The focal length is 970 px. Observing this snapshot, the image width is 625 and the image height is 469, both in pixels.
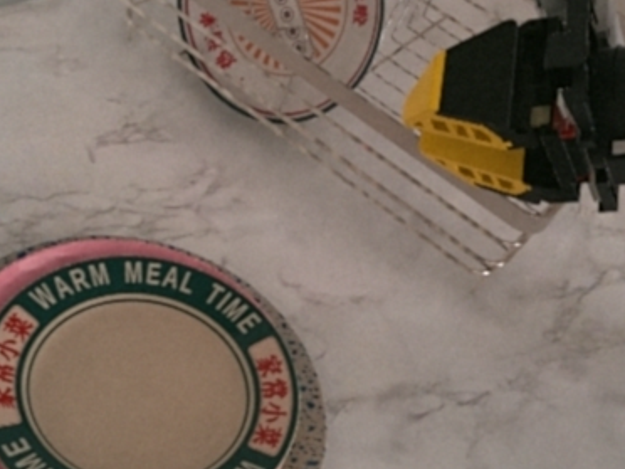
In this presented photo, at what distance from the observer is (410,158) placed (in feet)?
2.730

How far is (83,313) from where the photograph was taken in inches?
22.33

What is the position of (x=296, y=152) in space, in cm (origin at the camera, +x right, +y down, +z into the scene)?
(-1.4, -6.7, 79.5)

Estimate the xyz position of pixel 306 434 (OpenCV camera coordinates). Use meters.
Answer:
(-0.004, 0.119, 0.576)

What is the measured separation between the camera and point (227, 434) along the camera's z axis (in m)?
0.539

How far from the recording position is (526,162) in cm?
50.7

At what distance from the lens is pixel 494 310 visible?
0.741 metres

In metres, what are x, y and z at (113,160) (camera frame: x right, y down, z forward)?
(-0.151, -0.055, 0.727)

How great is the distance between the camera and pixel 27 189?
26.90 inches

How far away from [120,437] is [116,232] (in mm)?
197

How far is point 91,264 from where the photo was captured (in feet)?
1.907

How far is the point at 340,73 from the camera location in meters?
0.741

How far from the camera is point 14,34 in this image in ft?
2.591
